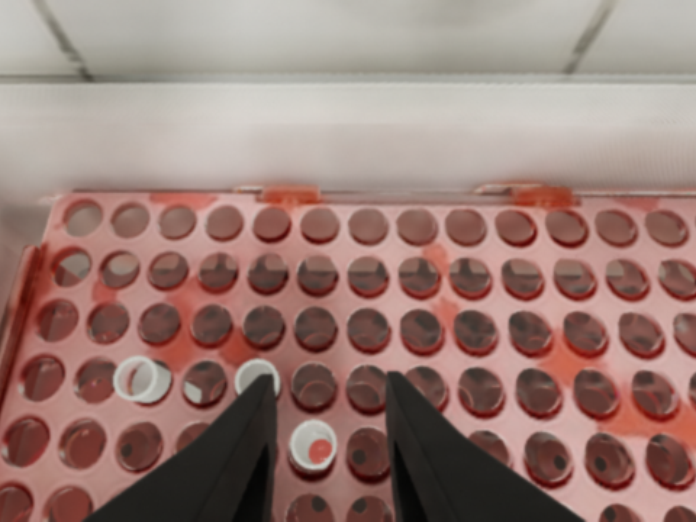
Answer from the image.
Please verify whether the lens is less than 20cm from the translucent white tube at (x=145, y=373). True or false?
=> True.
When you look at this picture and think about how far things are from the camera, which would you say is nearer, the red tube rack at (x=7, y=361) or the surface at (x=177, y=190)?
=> The red tube rack at (x=7, y=361).
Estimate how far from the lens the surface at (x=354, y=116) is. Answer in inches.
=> 6in.
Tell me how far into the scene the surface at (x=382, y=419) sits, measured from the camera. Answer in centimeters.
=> 14cm.
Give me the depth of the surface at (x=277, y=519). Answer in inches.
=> 5in.
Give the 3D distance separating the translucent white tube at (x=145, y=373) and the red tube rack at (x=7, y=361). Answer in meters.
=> 0.04m.
